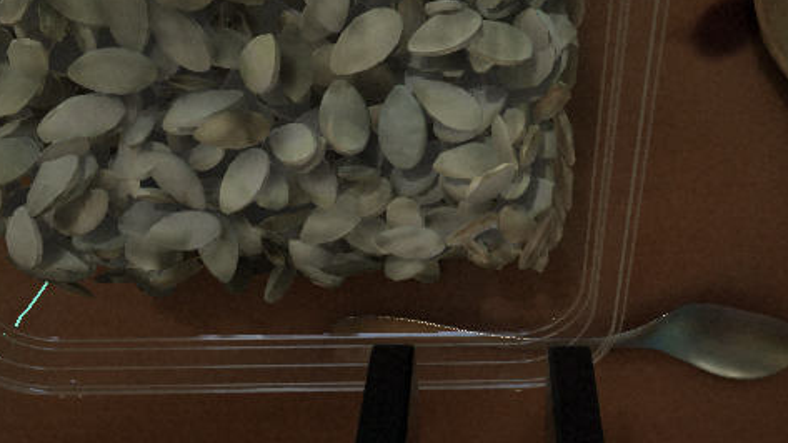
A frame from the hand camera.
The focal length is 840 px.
which way to nudge the arm for the pumpkin seed at pixel x=344, y=107, left or right
Answer in a sentence.
For the pumpkin seed at pixel x=344, y=107, it's left.
The spot at pixel x=202, y=227 is on the left or the right of the end effector? Tell me briefly.
Left, no doubt.
can u tell if the spot at pixel x=387, y=265 is left or right of gripper
Tell me briefly.
The spot at pixel x=387, y=265? left.
Going 2 inches along the direction the fingers point: short of the pumpkin seed at pixel x=344, y=107 still?
Yep
